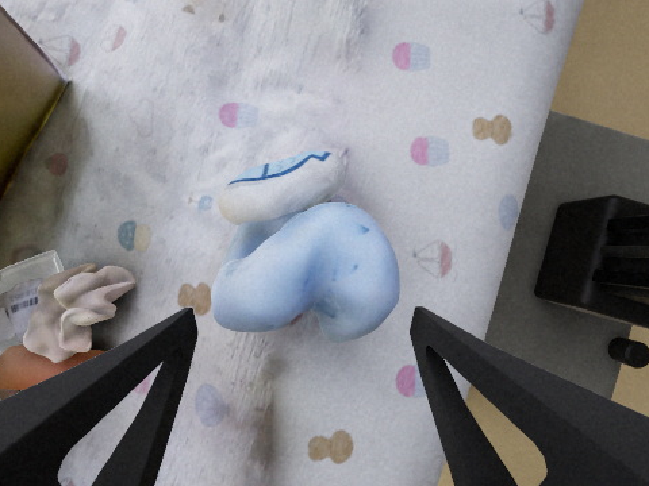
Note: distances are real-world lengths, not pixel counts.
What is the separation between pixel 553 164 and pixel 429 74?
16.28 inches

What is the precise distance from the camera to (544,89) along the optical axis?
0.206 metres

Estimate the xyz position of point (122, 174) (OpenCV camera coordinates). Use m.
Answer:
(-0.135, -0.045, 0.182)

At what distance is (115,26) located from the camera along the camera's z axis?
0.630 ft

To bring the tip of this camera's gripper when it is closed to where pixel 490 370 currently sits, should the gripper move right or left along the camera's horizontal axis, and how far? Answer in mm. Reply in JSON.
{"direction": "right", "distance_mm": 48}

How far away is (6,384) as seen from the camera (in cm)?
15.9

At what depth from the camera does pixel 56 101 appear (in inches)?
7.66

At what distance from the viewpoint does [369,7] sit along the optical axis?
0.192 metres

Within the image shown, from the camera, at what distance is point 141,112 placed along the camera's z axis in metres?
0.178

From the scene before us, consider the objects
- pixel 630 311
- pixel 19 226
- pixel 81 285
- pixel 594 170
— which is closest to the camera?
pixel 81 285

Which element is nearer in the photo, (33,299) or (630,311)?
(33,299)

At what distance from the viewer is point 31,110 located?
0.174m

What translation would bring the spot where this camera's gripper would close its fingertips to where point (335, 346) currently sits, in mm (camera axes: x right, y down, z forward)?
(14, 31, 57)

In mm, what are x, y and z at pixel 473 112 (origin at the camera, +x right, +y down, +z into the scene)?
(98, -86, 195)

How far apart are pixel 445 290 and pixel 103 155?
239 mm

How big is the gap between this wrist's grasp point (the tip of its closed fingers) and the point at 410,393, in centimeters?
10.7

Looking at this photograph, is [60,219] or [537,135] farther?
[537,135]

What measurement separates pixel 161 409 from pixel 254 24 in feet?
0.742

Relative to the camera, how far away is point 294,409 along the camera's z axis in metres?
0.163

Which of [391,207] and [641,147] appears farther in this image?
[641,147]

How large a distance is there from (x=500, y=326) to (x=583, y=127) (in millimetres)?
348

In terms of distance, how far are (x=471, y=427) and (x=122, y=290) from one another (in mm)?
199

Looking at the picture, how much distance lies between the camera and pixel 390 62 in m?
0.193

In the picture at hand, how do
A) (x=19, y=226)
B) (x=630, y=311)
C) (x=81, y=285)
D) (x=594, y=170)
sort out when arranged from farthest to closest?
(x=594, y=170) > (x=630, y=311) > (x=19, y=226) > (x=81, y=285)

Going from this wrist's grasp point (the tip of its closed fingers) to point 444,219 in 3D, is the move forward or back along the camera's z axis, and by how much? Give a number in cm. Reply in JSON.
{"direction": "forward", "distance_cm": 7.4}

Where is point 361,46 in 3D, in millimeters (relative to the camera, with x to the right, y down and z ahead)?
(24, -130, 191)

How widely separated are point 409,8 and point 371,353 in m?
0.227
